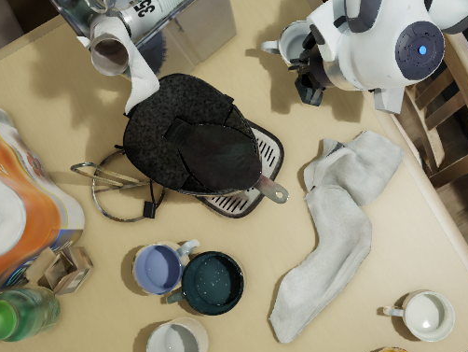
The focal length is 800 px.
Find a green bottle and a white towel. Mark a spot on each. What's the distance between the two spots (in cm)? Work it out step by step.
Green bottle: pixel (34, 314), depth ≈ 130.5 cm
White towel: pixel (356, 166), depth ≈ 132.8 cm
Difference across the image ≈ 58.4 cm
Depth difference = 132.8 − 130.5 = 2.3 cm
Total distance = √(difference across the image² + depth difference²) = √(58.4² + 2.3²) = 58.4 cm
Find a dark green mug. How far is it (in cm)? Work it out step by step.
Position in the image: (199, 284)
Edges: (195, 310), (230, 254)
Size in pixels = √((230 − 195)² + (310 − 254)²) = 66 px
Physical size ≈ 11.4 cm
Depth = focal length × physical size / size in pixels = 800 × 11.4 / 66 = 138.2 cm
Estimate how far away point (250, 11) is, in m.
1.458
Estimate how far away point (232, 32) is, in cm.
141.3
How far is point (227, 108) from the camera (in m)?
1.120
